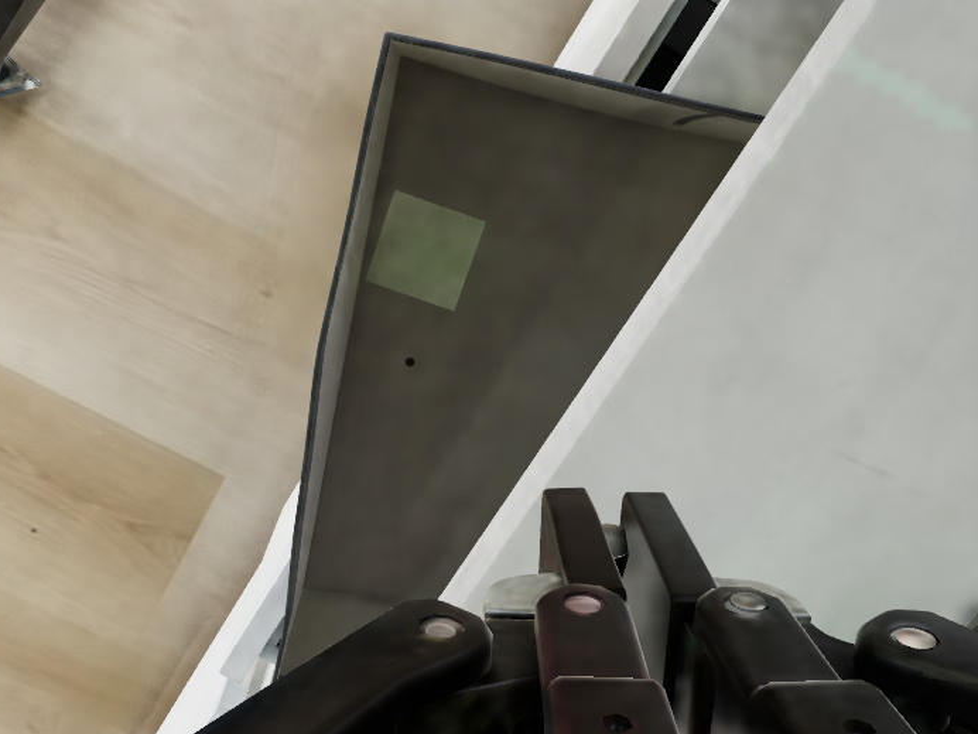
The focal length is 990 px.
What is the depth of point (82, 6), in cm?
84.2
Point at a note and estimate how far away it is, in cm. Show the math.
Location: (426, 238)
Opposite edges: (380, 235), (470, 266)
Span in the image = √((470 - 380)² + (266 - 235)²) = 95 px
Actual span ≈ 4.9 cm
Depth = focal length · actual span / span in the image = 990 · 4.9 / 95 = 51.1 cm
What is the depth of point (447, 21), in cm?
84.7
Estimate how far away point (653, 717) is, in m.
0.093
